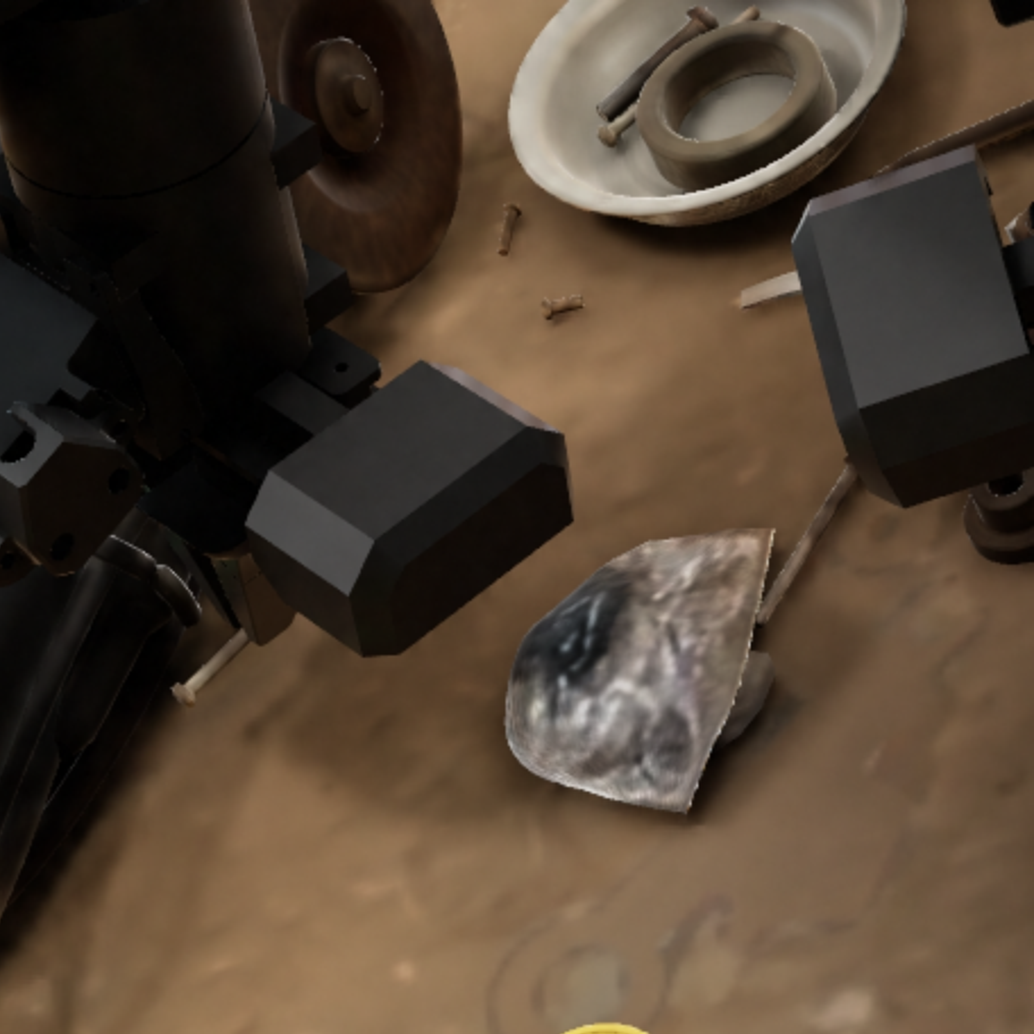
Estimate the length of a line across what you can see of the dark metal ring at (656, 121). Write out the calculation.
True span ≈ 4.9 cm
Edges: (645, 144), (821, 56)
Apparent span = √((821 - 645)² + (144 - 56)²) = 197 px
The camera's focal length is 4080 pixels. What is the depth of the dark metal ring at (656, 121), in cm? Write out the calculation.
Depth = focal length × true span / apparent span = 4080 × 4.9 / 197 = 101.5 cm
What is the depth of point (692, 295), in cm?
100.7
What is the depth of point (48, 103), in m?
0.822
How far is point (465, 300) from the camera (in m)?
1.040
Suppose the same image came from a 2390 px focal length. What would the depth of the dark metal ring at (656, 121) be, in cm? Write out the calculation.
Depth = focal length × true span / apparent span = 2390 × 4.9 / 197 = 59.4 cm
